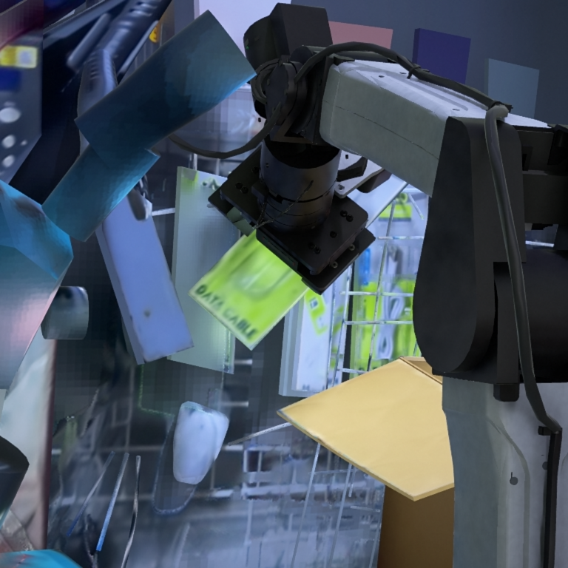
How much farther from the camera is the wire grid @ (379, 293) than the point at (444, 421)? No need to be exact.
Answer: Roughly 15in
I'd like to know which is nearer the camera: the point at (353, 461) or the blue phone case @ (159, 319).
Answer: The point at (353, 461)
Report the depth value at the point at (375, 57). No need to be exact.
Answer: Roughly 32in
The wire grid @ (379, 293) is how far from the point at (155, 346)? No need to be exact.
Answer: Roughly 11in
